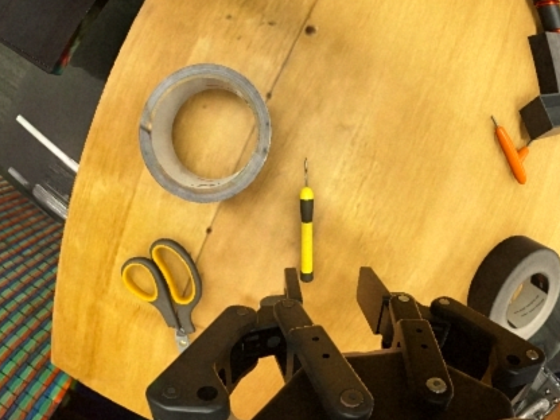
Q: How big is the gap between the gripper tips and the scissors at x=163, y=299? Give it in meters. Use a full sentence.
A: The separation between the fingertips and the scissors at x=163, y=299 measures 0.175 m.
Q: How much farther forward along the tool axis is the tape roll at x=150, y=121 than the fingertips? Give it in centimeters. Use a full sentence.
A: Along the tool axis, the tape roll at x=150, y=121 sits beyond the tool tip by 5.6 cm.
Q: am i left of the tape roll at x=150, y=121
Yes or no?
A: no
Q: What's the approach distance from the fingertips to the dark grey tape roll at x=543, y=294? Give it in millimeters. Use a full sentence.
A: In the pointing direction, the distance still to close between the jaws and the dark grey tape roll at x=543, y=294 is 65 mm.
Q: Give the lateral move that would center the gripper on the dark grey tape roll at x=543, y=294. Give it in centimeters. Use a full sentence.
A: Relative to the jaws, the side-to-side position of the dark grey tape roll at x=543, y=294 is 29.1 cm to the right.
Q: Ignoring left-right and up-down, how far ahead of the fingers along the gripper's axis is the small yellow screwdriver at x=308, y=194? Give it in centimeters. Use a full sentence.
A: The forward offset of the small yellow screwdriver at x=308, y=194 from the gripper's fingertips along the gripper's axis is 9.3 cm.
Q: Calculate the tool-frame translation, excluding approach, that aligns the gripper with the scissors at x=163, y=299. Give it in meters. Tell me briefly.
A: Go 0.132 m to the left and 0.068 m down.
